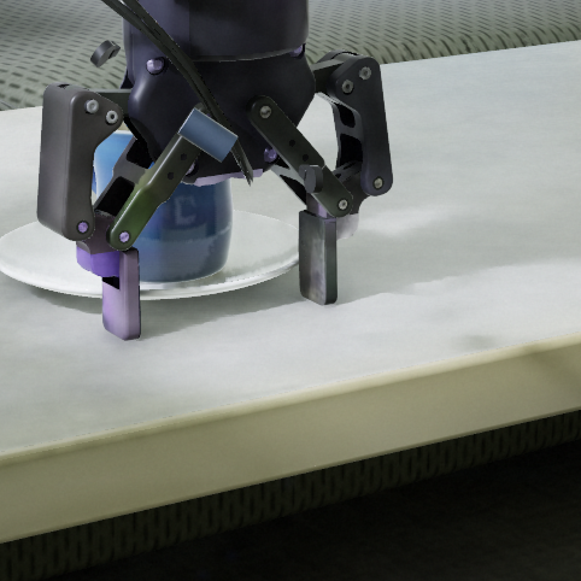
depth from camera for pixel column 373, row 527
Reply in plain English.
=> Looking through the camera, pixel column 373, row 527 is about 1.80 m away.
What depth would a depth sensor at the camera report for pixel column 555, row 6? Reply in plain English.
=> The picture puts pixel column 555, row 6 at a depth of 1.74 m.
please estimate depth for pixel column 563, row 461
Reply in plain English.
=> In camera coordinates, pixel column 563, row 461 has a depth of 1.94 m.
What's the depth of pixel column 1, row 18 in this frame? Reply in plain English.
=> The camera sees pixel column 1, row 18 at a depth of 1.71 m.
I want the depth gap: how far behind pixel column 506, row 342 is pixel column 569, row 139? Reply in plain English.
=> Compared with pixel column 506, row 342, pixel column 569, row 139 is farther from the lens by 0.36 m.
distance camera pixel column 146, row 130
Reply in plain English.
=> As far as I can tell, pixel column 146, row 130 is 0.83 m from the camera.
